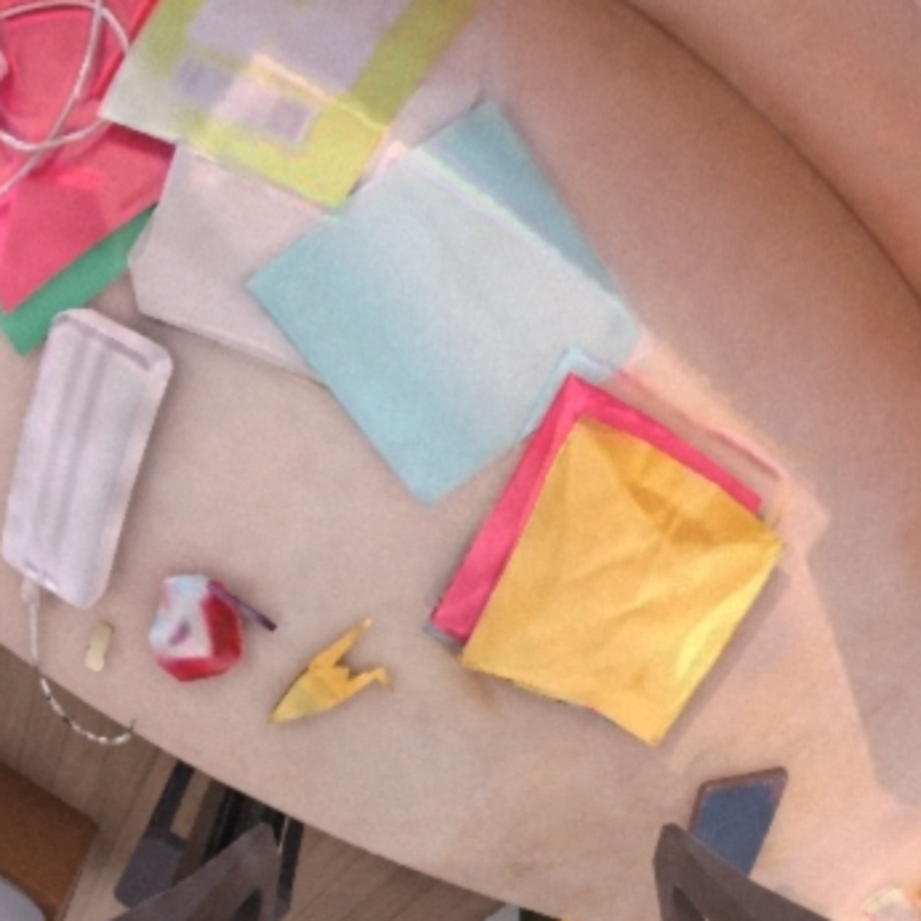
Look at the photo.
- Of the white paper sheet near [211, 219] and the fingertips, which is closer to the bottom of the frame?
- The fingertips are closer to the bottom edge than the white paper sheet near [211, 219].
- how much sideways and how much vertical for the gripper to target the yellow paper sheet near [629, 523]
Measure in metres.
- To line the gripper up with the yellow paper sheet near [629, 523], it should move 0.086 m right and 0.019 m up.
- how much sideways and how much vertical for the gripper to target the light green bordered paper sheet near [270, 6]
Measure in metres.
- To line the gripper up with the light green bordered paper sheet near [270, 6], it should move 0.095 m left and 0.290 m up.
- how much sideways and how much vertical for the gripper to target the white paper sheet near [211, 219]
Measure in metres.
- To line the gripper up with the white paper sheet near [211, 219], it should move 0.122 m left and 0.176 m up.
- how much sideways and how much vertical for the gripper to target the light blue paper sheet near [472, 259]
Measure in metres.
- To line the gripper up with the light blue paper sheet near [472, 259], it should move 0.003 m right and 0.149 m up.
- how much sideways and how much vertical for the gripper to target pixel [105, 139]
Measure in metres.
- To line the gripper up with pixel [105, 139], it should move 0.184 m left and 0.232 m up.
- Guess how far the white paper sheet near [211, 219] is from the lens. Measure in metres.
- The white paper sheet near [211, 219] lies at roughly 0.244 m from the camera.
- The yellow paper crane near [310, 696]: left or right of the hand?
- In this image, the yellow paper crane near [310, 696] sits on the gripper's left.
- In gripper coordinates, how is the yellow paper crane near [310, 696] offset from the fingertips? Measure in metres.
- The fingertips will meet the yellow paper crane near [310, 696] after a gripper-frame move of 0.091 m left, 0.087 m down and 0.197 m forward.
